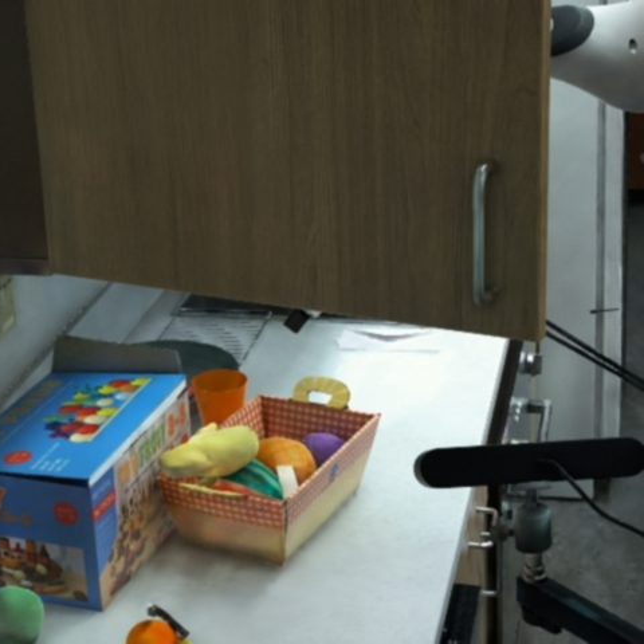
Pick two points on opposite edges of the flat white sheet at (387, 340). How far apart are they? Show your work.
Actual span ≈ 17.1 cm
Endpoints: (335, 340), (442, 340)
Span in pixels = 442 - 335 = 107 px
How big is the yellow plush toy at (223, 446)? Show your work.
Actual span ≈ 11.4 cm
Endpoints: (175, 477), (252, 428)
Span in pixels = √((252 - 175)² + (477 - 428)²) = 91 px
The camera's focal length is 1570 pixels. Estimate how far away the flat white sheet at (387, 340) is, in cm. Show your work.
Depth = focal length · actual span / span in pixels = 1570 · 17.1 / 107 = 250.9 cm
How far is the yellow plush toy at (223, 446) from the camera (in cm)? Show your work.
Depth = focal length · actual span / span in pixels = 1570 · 11.4 / 91 = 196.7 cm
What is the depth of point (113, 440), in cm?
183.6
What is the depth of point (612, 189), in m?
3.49
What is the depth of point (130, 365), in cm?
202.3
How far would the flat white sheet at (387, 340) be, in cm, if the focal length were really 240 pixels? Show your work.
Depth = focal length · actual span / span in pixels = 240 · 17.1 / 107 = 38.4 cm
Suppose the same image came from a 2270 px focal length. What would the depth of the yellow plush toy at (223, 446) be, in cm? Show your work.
Depth = focal length · actual span / span in pixels = 2270 · 11.4 / 91 = 284.4 cm
